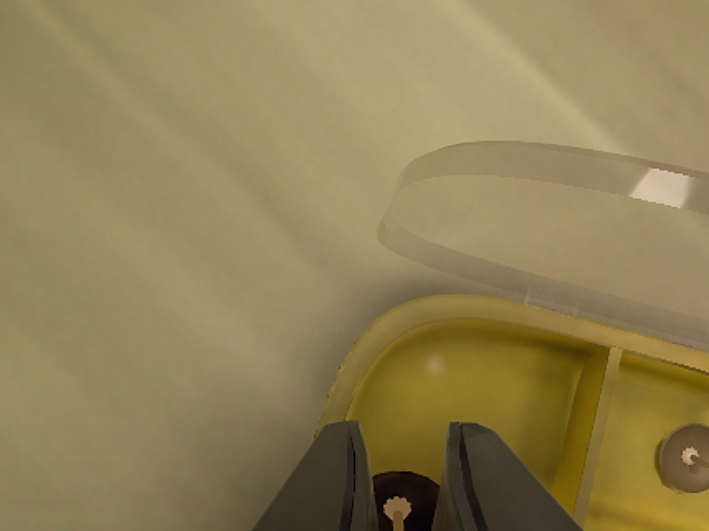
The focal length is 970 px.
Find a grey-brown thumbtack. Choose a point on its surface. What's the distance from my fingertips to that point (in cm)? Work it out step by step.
Where the fingertips would meet: at (397, 484), depth ≈ 9.1 cm
Grey-brown thumbtack: at (694, 455), depth ≈ 14.4 cm
Ahead = object depth − fingertip depth = 14.4 − 9.1 = 5.3 cm
Right of the fingertips ≈ 4.5 cm
Down from the fingertips ≈ 1.0 cm
Total distance = √(ahead² + right² + down²) = √(5.3² + 4.5² + 1.0²) = 7.0 cm
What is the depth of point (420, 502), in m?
0.092
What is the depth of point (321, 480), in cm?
7.4
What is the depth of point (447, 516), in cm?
7.5
